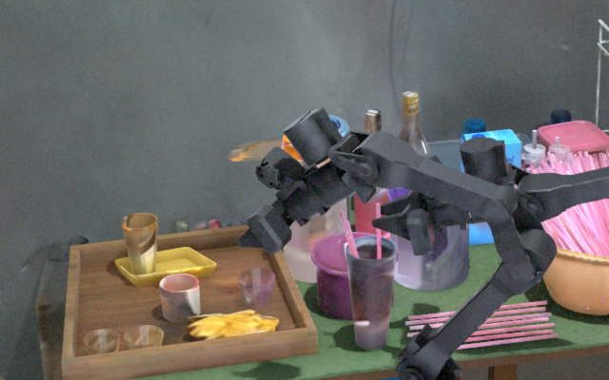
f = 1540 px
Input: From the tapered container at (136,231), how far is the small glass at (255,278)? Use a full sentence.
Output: Taking depth into account, the tapered container at (136,231) and the small glass at (255,278) are 0.7 ft apart.
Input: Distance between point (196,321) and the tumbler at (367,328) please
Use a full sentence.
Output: The distance of point (196,321) from the tumbler at (367,328) is about 0.9 ft.
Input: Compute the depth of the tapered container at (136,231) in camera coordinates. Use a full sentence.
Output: From the lens, the tapered container at (136,231) is about 8.7 ft away.
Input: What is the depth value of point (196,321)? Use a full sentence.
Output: Point (196,321) is at a depth of 8.4 ft.
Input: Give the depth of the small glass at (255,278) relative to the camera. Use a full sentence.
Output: The small glass at (255,278) appears at a camera distance of 8.7 ft.
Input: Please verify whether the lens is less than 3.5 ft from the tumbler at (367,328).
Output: No.
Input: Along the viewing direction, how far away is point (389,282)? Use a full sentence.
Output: By my estimate, point (389,282) is 8.0 ft from the camera.
